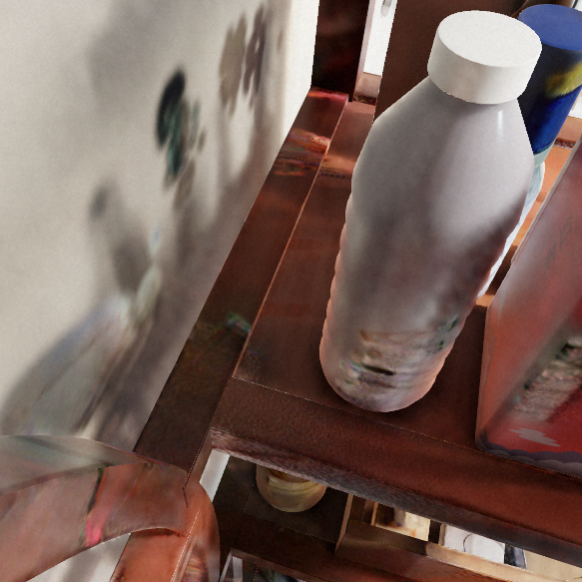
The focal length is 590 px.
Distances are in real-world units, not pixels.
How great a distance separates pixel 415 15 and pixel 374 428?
23.5cm

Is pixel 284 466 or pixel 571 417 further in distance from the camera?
pixel 284 466

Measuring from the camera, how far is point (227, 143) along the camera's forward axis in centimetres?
39.0

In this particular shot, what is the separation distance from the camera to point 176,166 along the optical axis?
1.039 feet

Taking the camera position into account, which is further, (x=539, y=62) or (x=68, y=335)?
(x=68, y=335)

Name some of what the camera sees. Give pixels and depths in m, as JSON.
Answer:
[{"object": "bottle", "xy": [439, 200], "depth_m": 0.184}]

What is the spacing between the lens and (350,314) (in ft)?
0.806

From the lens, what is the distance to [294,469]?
0.286 meters

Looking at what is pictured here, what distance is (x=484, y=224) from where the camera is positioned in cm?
19.0

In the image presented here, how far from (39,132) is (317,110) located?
0.885 feet

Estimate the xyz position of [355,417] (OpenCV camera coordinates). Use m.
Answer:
(0.031, 0.061, 0.285)

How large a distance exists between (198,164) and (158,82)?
81mm

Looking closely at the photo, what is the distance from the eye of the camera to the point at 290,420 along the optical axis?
0.282 m

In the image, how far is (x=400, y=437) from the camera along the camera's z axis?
0.280m

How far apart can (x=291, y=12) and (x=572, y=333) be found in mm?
346

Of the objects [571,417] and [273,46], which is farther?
[273,46]

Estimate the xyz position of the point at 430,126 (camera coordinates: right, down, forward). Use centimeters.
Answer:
(4.1, -4.9, 18.0)

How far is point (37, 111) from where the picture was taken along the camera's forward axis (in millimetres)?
192
